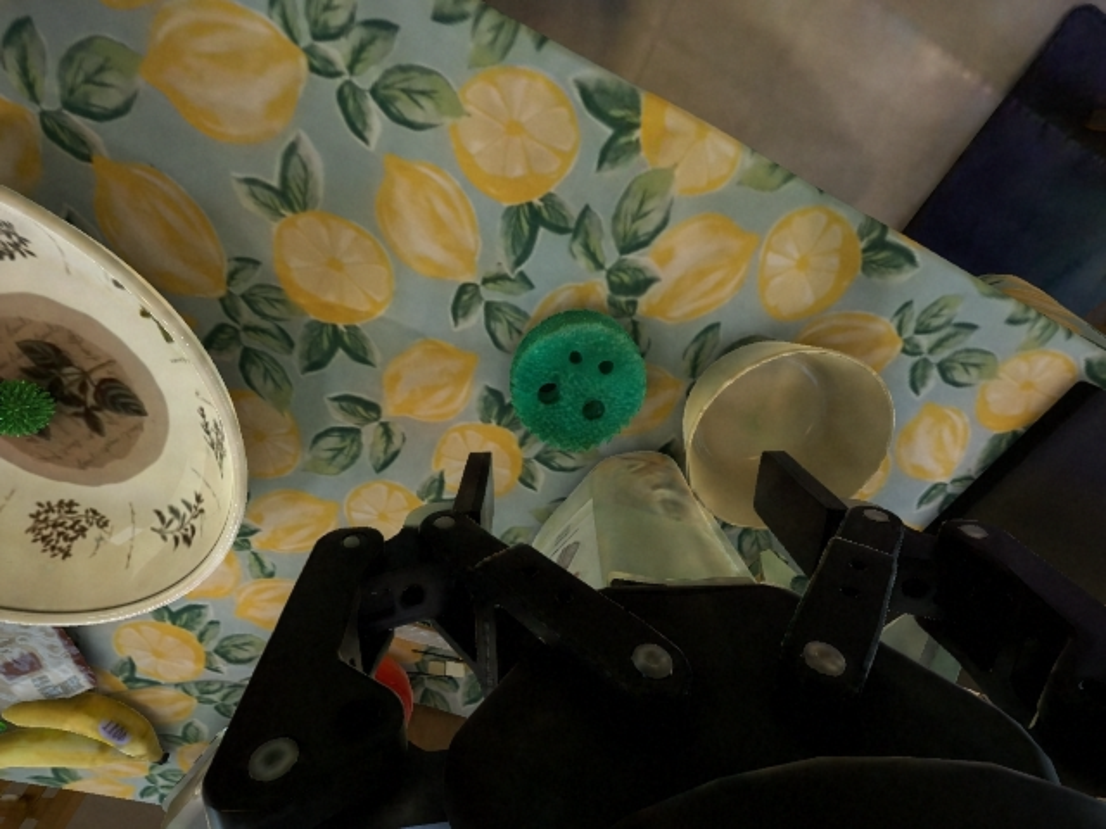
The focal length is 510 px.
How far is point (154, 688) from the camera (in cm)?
52.8
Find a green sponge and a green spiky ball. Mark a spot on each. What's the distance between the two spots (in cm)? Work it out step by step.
Green sponge: pixel (583, 341), depth ~ 34.1 cm
Green spiky ball: pixel (31, 413), depth ~ 34.9 cm
Offset across the image ~ 38.0 cm
Depth offset = 34.9 - 34.1 = 0.8 cm
Total distance = sqrt(offset across the image**2 + depth offset**2) = sqrt(38.0**2 + 0.8**2) = 38.0 cm
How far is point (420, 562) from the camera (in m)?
0.110
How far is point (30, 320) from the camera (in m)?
0.344
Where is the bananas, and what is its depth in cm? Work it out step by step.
Position in the image: (123, 731)
Edge pixels: (17, 729), (153, 729)
Span in the image = 153 - 17 = 136 px
Physical span ~ 15.1 cm
Distance from the camera = focal length * physical span / span in the image = 510 * 15.1 / 136 = 56.6 cm
